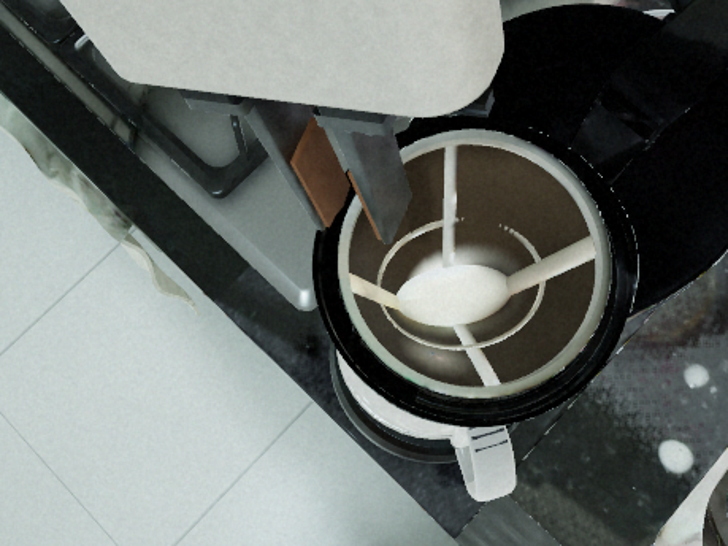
The stove grate @ 32,15 — depth? Measure in m. 0.715 m
Taking point 717,73 as the reference, how far behind it is the filter holder @ 489,254 in depth? Measure in m. 0.057 m
Between point 252,434 and point 727,113, which is at greater depth? point 252,434
Measure the straight-line distance from the stove grate @ 32,15 to the filter holder @ 489,254. Measure in m. 0.551 m
